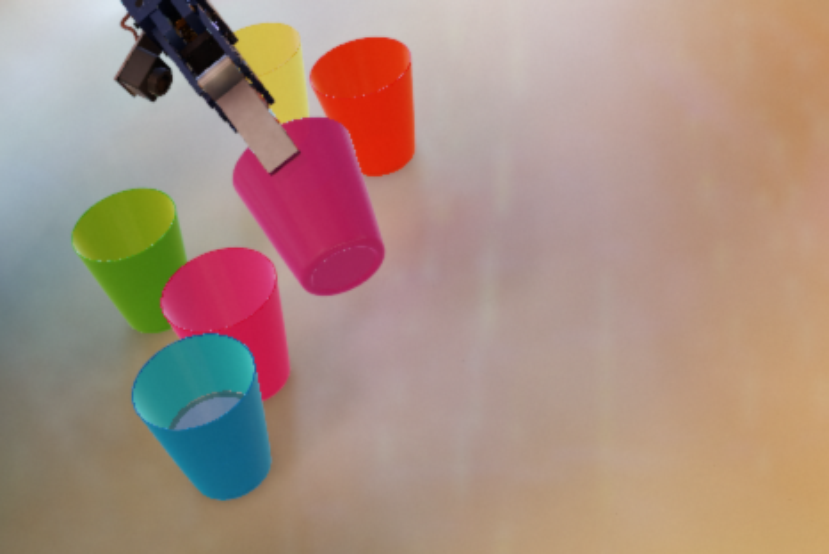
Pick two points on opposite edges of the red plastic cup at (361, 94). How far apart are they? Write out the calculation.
Physical size: about 10.4 cm
Endpoints: (359, 39), (366, 176)
Size in pixels = sqrt((366 - 359)^2 + (176 - 39)^2) = 137 px
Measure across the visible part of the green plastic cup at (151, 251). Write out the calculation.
Physical size: about 6.9 cm
Endpoints: (101, 288), (181, 230)
Size in pixels = sqrt((181 - 101)^2 + (288 - 230)^2) = 99 px
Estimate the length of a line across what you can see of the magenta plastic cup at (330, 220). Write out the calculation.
Physical size: about 8.3 cm
Endpoints: (291, 160), (368, 279)
Size in pixels = sqrt((368 - 291)^2 + (279 - 160)^2) = 142 px
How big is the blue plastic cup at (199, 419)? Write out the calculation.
Physical size: about 10.2 cm
Endpoints: (185, 336), (214, 498)
Size in pixels = sqrt((214 - 185)^2 + (498 - 336)^2) = 165 px
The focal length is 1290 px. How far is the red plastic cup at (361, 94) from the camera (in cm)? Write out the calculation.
Distance from the camera = focal length * physical size / size in pixels = 1290 * 10.4 / 137 = 97.9 cm
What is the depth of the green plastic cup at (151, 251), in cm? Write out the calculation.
Distance from the camera = focal length * physical size / size in pixels = 1290 * 6.9 / 99 = 89.9 cm
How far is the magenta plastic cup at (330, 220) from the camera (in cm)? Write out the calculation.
Distance from the camera = focal length * physical size / size in pixels = 1290 * 8.3 / 142 = 75.4 cm
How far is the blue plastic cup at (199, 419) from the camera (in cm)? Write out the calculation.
Distance from the camera = focal length * physical size / size in pixels = 1290 * 10.2 / 165 = 79.7 cm
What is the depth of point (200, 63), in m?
0.773
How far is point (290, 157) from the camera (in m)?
0.738
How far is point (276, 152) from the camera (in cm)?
73.9
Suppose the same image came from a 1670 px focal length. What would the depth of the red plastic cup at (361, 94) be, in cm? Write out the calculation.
Distance from the camera = focal length * physical size / size in pixels = 1670 * 10.4 / 137 = 126.8 cm
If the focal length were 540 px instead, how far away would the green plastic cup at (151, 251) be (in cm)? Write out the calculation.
Distance from the camera = focal length * physical size / size in pixels = 540 * 6.9 / 99 = 37.6 cm
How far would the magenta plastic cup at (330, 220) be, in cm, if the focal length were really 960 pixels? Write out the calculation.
Distance from the camera = focal length * physical size / size in pixels = 960 * 8.3 / 142 = 56.1 cm
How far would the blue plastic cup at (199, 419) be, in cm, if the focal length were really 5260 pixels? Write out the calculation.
Distance from the camera = focal length * physical size / size in pixels = 5260 * 10.2 / 165 = 325.2 cm
